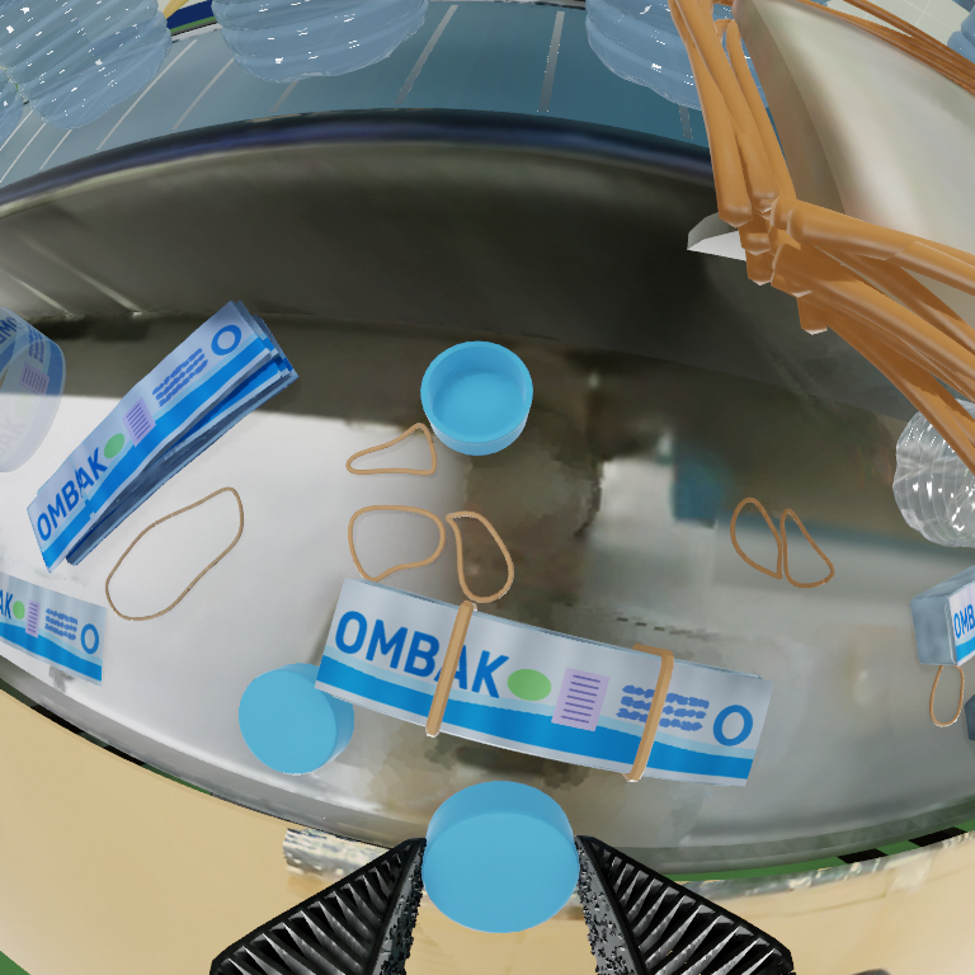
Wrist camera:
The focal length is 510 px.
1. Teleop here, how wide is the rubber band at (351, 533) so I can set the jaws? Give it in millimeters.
21 mm
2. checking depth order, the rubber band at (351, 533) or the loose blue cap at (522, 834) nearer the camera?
the loose blue cap
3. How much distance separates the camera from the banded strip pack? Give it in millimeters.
109 mm
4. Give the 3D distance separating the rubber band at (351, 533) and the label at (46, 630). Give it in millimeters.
145 mm
